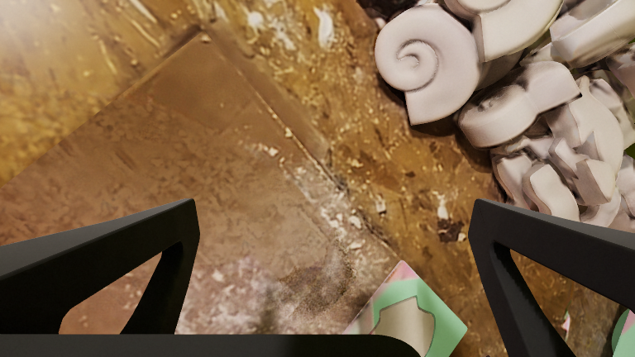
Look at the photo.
Input: Compute the depth of the green square slab seen at (x=449, y=336) in camera coordinates.
A) 58.4 cm B) 28.1 cm
Output: B
Input: Can you tell if the spiral shell seen at (x=438, y=49) is more than 15 cm away from the camera?
A) No B) Yes
Output: B
Input: Ranking the surface at (x=302, y=217) and the surface at (x=508, y=181) by distance from the camera, which comes out farther?
A) the surface at (x=508, y=181) B) the surface at (x=302, y=217)
Output: A
Input: How far is the surface at (x=627, y=119) from where the picture was taken?
A) 29.1 cm B) 17.3 cm
Output: A
Input: What's the straight distance from the spiral shell seen at (x=438, y=49) over to the green square slab seen at (x=449, y=336)?
A) 20.1 cm B) 34.0 cm
Output: A
Input: The surface at (x=412, y=83) — depth?
A) 16.0 cm B) 26.3 cm
Output: B
Input: How far away does the surface at (x=166, y=278) sit from the point where this was shot?
A) 10.2 cm B) 3.4 cm C) 1.9 cm D) 5.9 cm
Output: A
